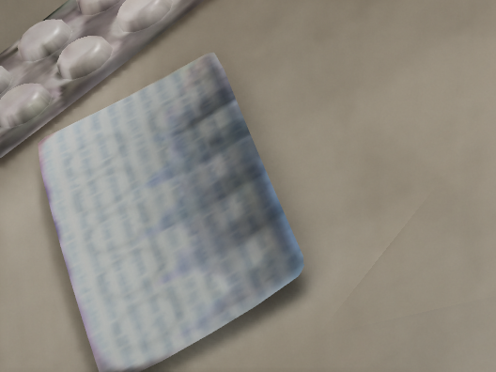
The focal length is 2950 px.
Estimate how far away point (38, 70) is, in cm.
50.7
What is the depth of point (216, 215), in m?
0.435
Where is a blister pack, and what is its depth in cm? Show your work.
Location: (185, 255)
Endpoints: (64, 258), (266, 172)
Size in pixels = √((266 - 64)² + (258 - 172)²) = 220 px
Real size ≈ 3.4 cm
Depth = focal length × real size / size in pixels = 2950 × 3.4 / 220 = 45.6 cm
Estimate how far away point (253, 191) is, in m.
0.435
